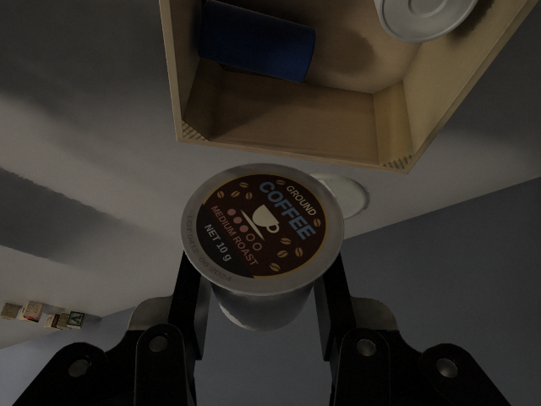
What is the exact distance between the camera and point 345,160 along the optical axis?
206 mm

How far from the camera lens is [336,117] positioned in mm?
222

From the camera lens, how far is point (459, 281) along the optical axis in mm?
310

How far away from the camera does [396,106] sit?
0.220m

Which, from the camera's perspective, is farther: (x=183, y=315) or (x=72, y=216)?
(x=72, y=216)

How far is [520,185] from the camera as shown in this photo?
308mm

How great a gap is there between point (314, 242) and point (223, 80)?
0.152 m

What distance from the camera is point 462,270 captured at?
0.312 m

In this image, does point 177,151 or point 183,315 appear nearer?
point 183,315

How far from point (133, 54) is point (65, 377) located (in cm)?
20.1

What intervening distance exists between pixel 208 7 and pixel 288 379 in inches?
14.11

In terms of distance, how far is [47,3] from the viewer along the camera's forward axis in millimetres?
206

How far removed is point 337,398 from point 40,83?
279mm

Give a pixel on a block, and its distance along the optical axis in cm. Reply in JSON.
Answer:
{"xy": [292, 43], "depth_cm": 18.4}

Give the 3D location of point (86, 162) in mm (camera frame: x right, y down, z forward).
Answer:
(-168, -37, 334)

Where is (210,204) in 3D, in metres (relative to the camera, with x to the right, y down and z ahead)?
(-0.019, 0.000, 0.117)

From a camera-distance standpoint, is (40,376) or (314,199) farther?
(314,199)

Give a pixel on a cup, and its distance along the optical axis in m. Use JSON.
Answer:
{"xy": [260, 270], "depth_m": 0.102}

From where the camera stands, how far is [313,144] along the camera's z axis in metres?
0.209
